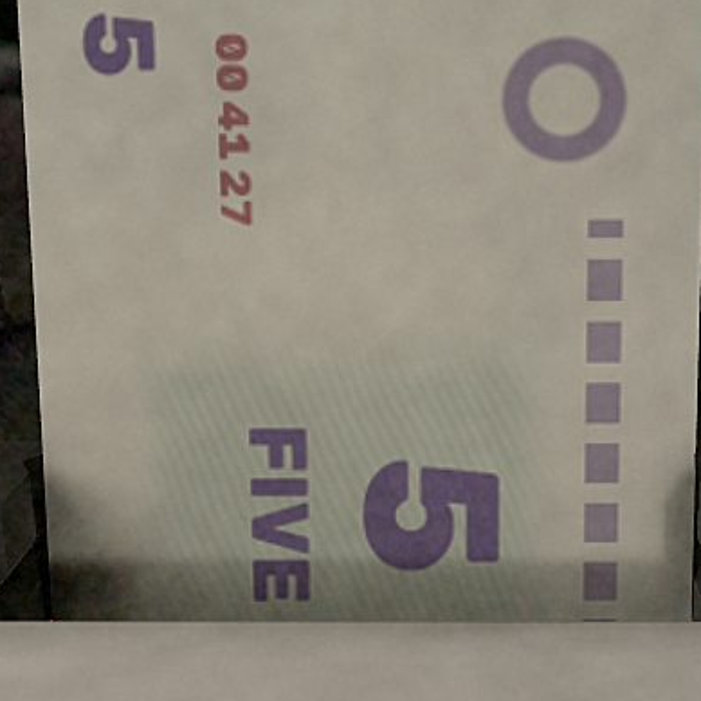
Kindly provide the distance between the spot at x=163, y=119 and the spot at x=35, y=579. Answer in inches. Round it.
2
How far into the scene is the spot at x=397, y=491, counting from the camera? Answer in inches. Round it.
4
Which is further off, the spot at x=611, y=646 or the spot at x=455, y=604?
spot at x=455, y=604
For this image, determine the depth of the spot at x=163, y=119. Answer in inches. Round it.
4
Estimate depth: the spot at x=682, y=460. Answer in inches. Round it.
4
